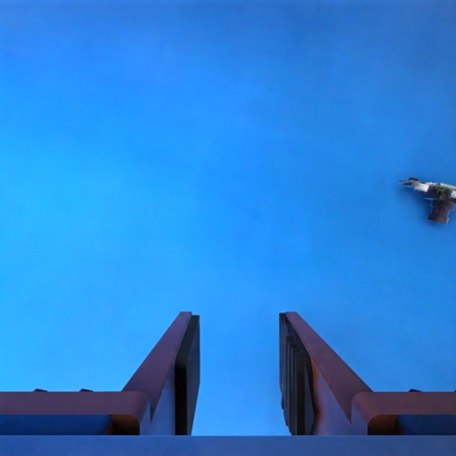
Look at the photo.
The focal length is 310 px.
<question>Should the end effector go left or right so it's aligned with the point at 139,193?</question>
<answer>Left.</answer>
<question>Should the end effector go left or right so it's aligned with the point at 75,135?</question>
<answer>Left.</answer>
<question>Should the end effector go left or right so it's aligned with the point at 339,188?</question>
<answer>Right.</answer>
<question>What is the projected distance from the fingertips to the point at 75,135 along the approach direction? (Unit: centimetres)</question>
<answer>Around 17.6 centimetres.</answer>
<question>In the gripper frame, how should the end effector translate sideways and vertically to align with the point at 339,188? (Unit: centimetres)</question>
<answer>9.2 centimetres to the right and 7.1 centimetres up.</answer>
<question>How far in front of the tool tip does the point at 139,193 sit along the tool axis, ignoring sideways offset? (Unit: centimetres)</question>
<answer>Around 15.2 centimetres.</answer>
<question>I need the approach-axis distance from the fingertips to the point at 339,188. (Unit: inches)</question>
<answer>Around 6.1 inches.</answer>
